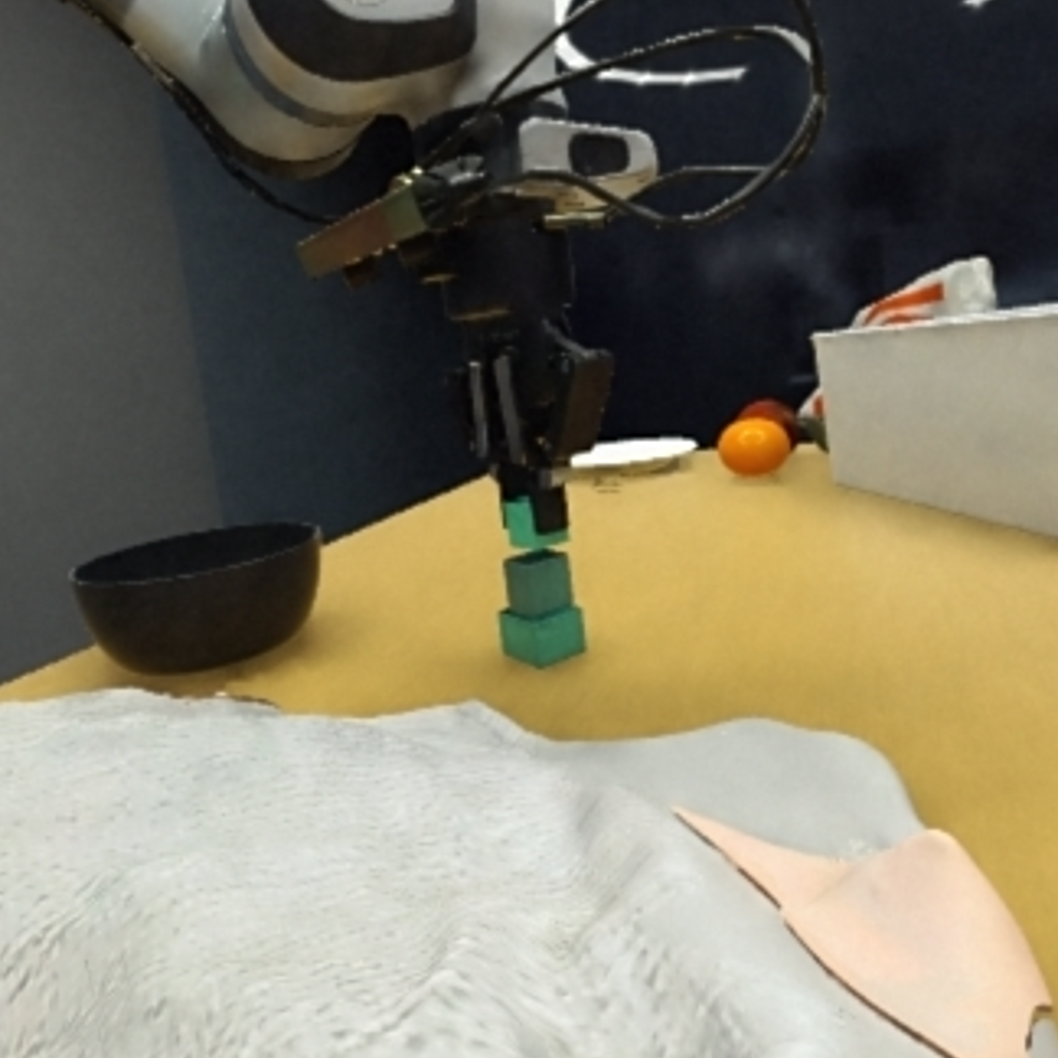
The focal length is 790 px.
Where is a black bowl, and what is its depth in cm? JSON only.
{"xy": [164, 631], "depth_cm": 48.5}
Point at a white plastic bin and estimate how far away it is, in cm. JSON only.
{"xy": [1033, 439], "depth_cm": 56.5}
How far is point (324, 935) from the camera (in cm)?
19.7
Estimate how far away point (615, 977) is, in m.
0.175
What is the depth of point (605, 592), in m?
0.577
